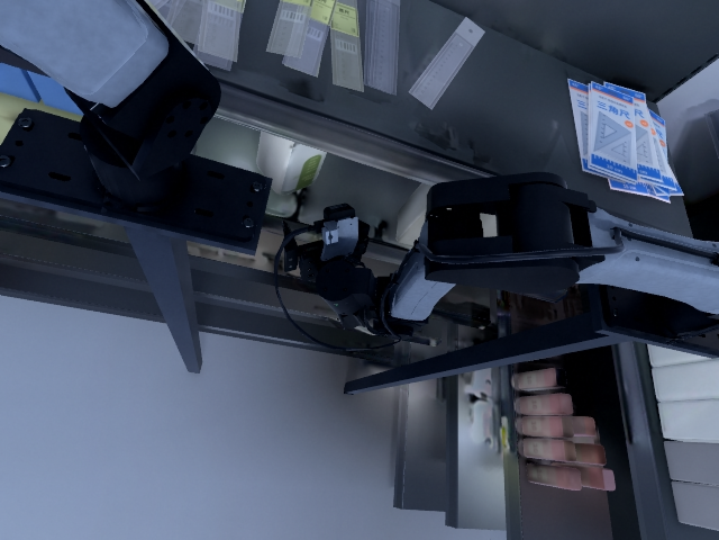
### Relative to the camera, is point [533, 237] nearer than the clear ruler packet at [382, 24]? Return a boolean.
true

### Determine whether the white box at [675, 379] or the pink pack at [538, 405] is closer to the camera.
the white box

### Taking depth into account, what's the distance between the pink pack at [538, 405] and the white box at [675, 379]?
approximately 345 millimetres

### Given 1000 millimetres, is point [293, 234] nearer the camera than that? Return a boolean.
true

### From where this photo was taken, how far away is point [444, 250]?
approximately 338 millimetres

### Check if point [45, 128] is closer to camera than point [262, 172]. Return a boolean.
true

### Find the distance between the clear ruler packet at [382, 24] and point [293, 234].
approximately 318 millimetres

